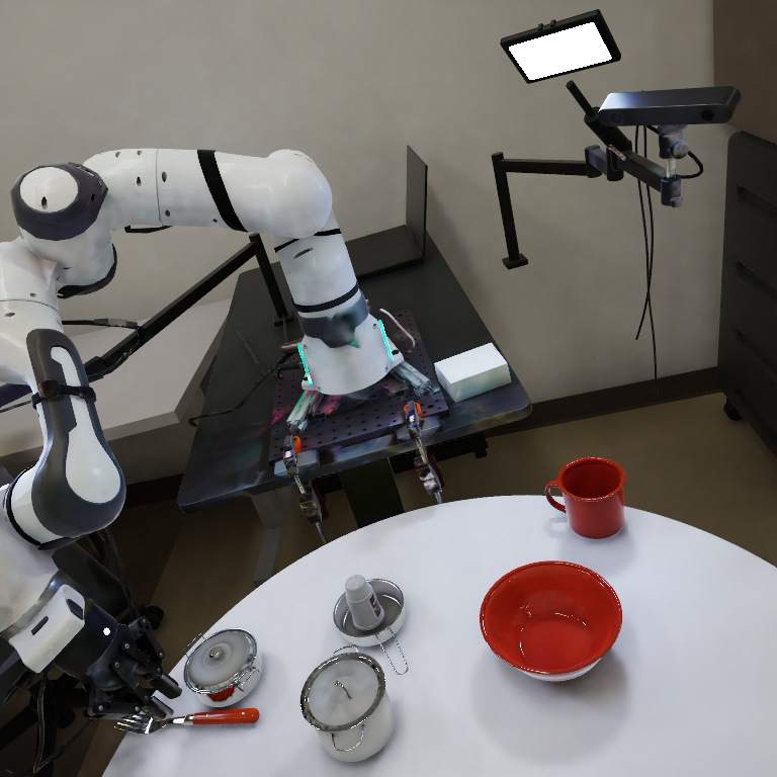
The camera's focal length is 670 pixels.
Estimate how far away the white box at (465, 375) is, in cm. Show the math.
Physical size ≈ 12.0 cm
Opposite edges: (441, 384), (504, 361)
Size in the image = √((504 − 441)² + (384 − 361)²) = 67 px
Depth = focal length × physical size / size in the image = 670 × 12.0 / 67 = 120.0 cm
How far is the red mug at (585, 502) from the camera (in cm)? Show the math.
Physical size ≈ 11.1 cm
Opposite edges: (585, 458), (585, 537)
Size in the image = 537 − 458 = 79 px
Depth = focal length × physical size / size in the image = 670 × 11.1 / 79 = 94.1 cm
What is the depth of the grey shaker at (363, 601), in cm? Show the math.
Physical size ≈ 7.8 cm
Opposite edges: (354, 574), (372, 629)
Size in the image = √((372 − 354)² + (629 − 574)²) = 58 px
Depth = focal length × physical size / size in the image = 670 × 7.8 / 58 = 90.1 cm
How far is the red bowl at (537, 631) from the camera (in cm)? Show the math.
Physical size ≈ 16.0 cm
Opposite edges: (496, 581), (604, 653)
Size in the image = √((604 − 496)² + (653 − 581)²) = 130 px
Depth = focal length × physical size / size in the image = 670 × 16.0 / 130 = 82.5 cm
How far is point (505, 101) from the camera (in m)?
1.913
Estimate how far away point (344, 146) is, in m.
1.983
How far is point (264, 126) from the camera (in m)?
1.961
